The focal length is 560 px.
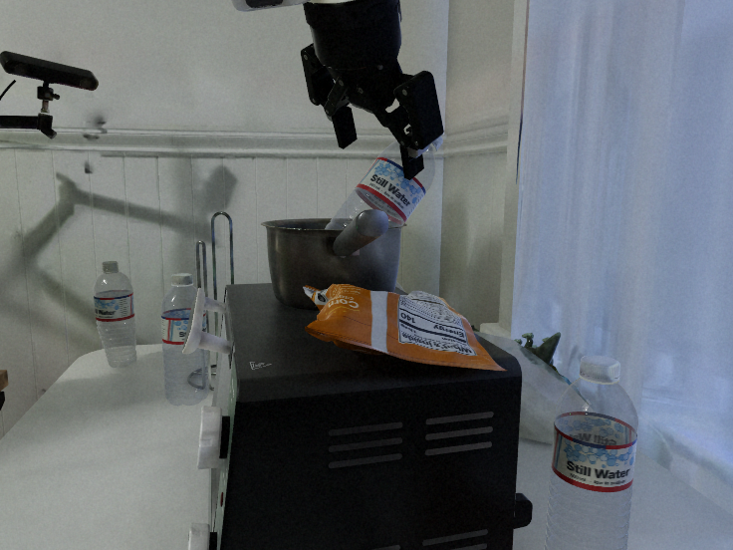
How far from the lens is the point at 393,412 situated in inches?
14.96

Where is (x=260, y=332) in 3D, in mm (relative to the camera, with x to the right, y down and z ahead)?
(-90, 48, 470)

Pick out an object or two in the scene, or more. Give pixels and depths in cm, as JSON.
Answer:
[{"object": "orange snack bag", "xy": [434, 334], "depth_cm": 40.0}, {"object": "clear water bottle", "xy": [604, 419], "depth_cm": 42.5}]

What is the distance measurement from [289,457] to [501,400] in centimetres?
15.5

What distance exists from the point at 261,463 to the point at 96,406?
0.573 metres

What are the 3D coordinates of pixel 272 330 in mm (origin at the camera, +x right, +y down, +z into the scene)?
(-81, 47, 477)

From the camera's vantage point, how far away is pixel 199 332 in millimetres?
456

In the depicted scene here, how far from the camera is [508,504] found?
0.418m

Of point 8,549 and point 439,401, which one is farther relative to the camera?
point 8,549

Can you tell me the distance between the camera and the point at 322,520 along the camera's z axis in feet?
1.241

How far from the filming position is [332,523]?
0.381 meters

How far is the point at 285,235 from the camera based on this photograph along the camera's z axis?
1.761ft

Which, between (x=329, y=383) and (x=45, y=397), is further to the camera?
(x=45, y=397)

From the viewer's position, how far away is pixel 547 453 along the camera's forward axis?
69.4 centimetres

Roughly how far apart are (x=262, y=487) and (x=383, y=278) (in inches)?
9.82

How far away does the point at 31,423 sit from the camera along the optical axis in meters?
0.761

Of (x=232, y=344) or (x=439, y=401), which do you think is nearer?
(x=439, y=401)

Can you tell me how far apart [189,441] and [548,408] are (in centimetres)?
46.8
